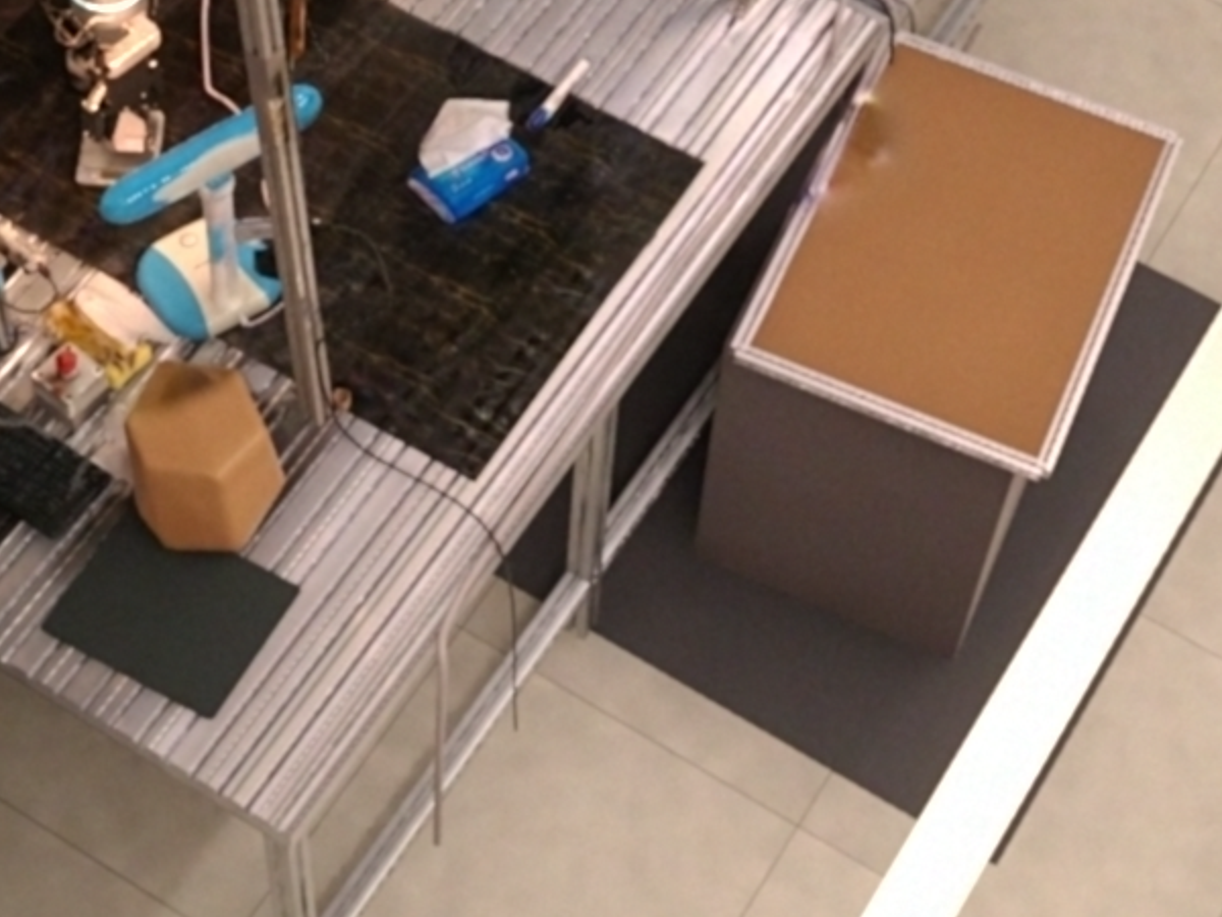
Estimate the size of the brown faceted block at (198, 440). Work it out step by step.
Physical size: about 24.3 cm
Edge pixels: (180, 361), (224, 549)
Size in pixels = sqrt((224 - 180)^2 + (549 - 361)^2) = 193 px
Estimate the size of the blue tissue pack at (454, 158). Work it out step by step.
Physical size: about 16.4 cm
Edge pixels: (411, 188), (509, 122)
Size in pixels = sqrt((509 - 411)^2 + (188 - 122)^2) = 118 px
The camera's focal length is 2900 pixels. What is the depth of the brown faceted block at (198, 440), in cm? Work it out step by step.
Distance from the camera = focal length * physical size / size in pixels = 2900 * 24.3 / 193 = 365.1 cm
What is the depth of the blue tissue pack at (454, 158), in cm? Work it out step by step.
Distance from the camera = focal length * physical size / size in pixels = 2900 * 16.4 / 118 = 403.1 cm
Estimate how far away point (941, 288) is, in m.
4.114
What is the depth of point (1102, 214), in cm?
420.6
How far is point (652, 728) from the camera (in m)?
4.394
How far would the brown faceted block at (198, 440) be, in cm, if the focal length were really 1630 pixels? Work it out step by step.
Distance from the camera = focal length * physical size / size in pixels = 1630 * 24.3 / 193 = 205.2 cm
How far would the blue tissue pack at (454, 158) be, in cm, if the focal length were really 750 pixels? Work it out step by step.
Distance from the camera = focal length * physical size / size in pixels = 750 * 16.4 / 118 = 104.2 cm
